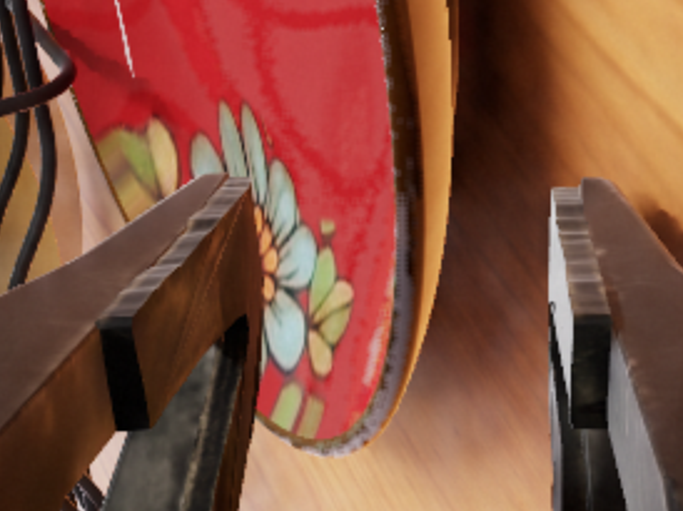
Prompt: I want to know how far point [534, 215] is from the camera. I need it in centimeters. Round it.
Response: 19 centimeters

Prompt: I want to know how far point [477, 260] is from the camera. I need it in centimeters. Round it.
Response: 21 centimeters

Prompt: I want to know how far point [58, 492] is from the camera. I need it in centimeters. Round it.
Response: 12 centimeters

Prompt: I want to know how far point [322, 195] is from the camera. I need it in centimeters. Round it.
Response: 24 centimeters

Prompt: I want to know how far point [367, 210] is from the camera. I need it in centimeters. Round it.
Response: 22 centimeters

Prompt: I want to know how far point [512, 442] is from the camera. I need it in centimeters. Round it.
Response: 22 centimeters

